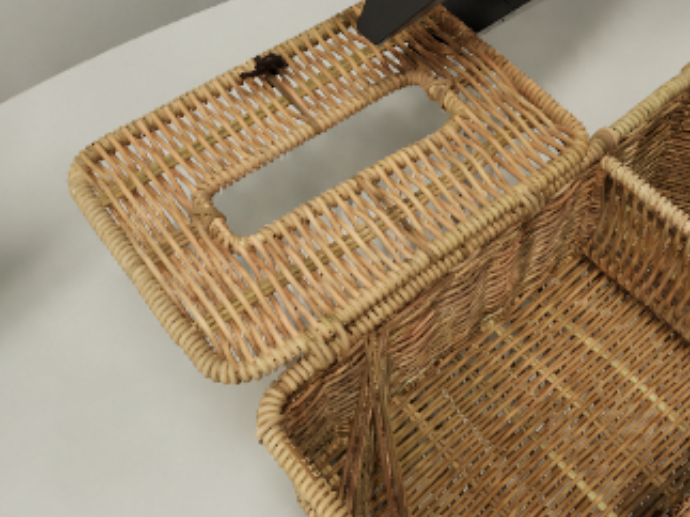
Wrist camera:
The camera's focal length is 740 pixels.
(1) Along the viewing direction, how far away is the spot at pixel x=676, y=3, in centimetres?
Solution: approx. 47.0 centimetres
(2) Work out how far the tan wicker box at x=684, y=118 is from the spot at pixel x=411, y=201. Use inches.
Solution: approx. 5.6 inches
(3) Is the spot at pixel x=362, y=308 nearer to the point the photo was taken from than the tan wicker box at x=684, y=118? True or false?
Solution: true
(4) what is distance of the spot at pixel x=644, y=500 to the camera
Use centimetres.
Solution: approx. 30.9 centimetres
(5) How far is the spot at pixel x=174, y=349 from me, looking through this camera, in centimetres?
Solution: approx. 37.4 centimetres
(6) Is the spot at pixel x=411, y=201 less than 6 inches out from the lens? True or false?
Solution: false
